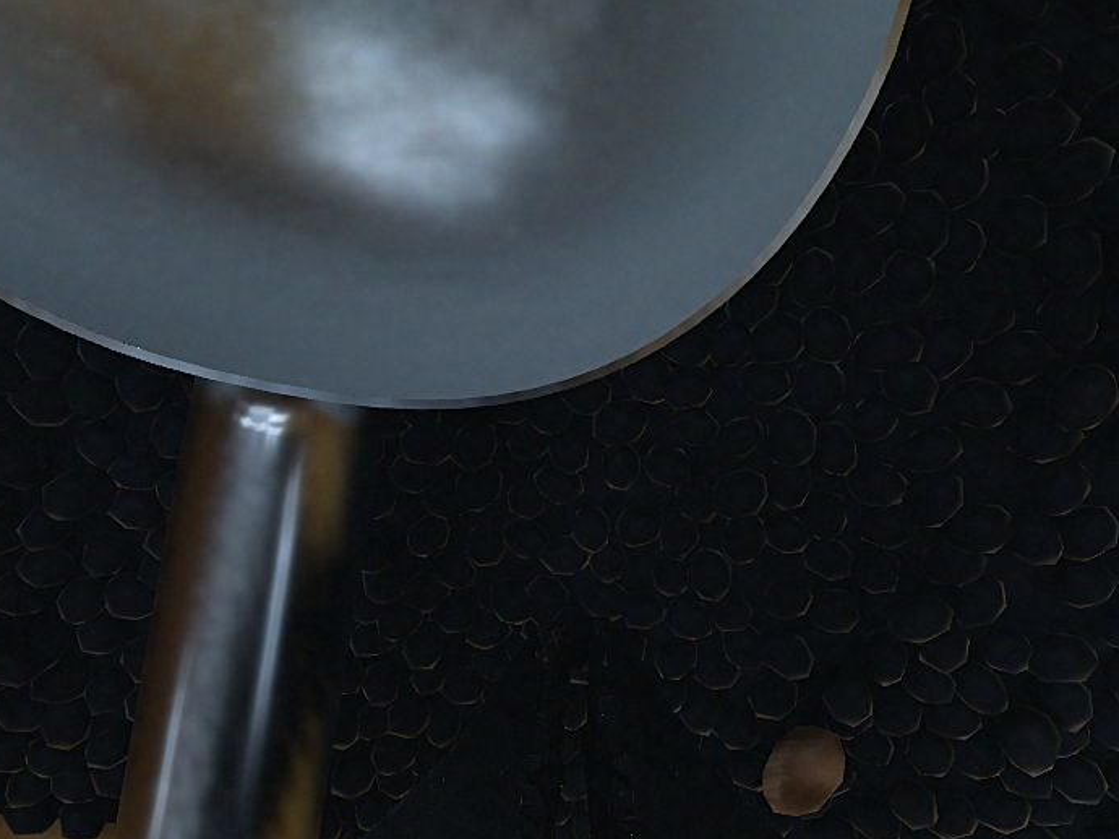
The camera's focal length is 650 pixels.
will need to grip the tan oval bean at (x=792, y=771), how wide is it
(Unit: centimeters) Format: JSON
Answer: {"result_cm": 1.3}
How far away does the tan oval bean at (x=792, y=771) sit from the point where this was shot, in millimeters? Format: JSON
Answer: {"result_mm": 106}
